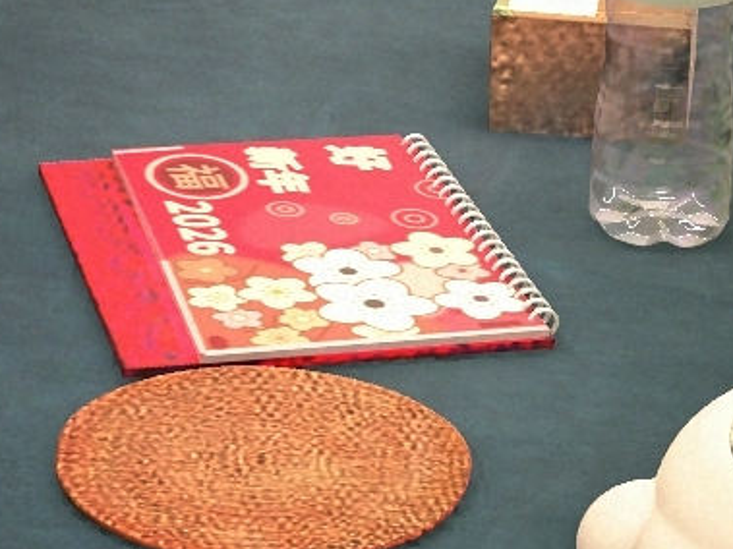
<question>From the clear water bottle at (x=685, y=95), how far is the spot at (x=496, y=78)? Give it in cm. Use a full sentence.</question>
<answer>Measured point to point, the clear water bottle at (x=685, y=95) and the spot at (x=496, y=78) are 15 cm apart.</answer>
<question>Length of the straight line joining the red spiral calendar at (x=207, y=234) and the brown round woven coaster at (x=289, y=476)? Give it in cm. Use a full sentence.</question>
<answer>The 3D distance between the red spiral calendar at (x=207, y=234) and the brown round woven coaster at (x=289, y=476) comes to 21 cm.</answer>
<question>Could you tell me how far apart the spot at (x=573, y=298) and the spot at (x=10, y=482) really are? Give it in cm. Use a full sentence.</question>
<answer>The spot at (x=573, y=298) and the spot at (x=10, y=482) are 29 cm apart.</answer>
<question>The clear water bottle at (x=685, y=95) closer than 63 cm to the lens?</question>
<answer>No.</answer>
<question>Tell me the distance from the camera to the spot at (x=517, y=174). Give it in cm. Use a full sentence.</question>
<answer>Looking through the camera, the spot at (x=517, y=174) is about 159 cm away.</answer>
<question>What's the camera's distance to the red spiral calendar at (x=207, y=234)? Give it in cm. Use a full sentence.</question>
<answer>Judging by eye, the red spiral calendar at (x=207, y=234) is 149 cm from the camera.</answer>
